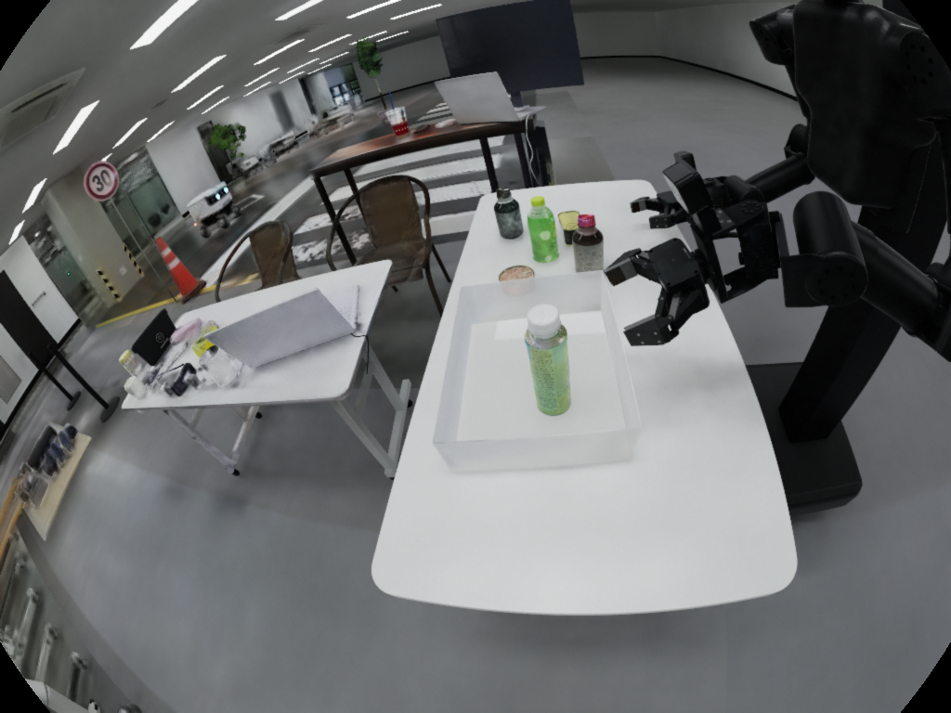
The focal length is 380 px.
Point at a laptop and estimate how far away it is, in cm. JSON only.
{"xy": [278, 330], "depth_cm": 88.9}
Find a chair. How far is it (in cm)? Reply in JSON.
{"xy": [397, 202], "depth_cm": 190.4}
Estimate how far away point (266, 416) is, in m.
1.854
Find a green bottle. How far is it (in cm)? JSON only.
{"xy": [542, 232], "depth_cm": 79.4}
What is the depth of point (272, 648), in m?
0.991
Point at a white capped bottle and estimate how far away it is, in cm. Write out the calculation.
Position in the image: (550, 380)
Edges: (530, 371), (570, 367)
Apparent size = sqrt((570 - 530)**2 + (371 - 367)**2) = 40 px
Real size ~ 5.4 cm
Distance from the camera = focal length * real size / apparent size = 380 * 5.4 / 40 = 51.3 cm
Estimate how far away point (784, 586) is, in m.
0.300
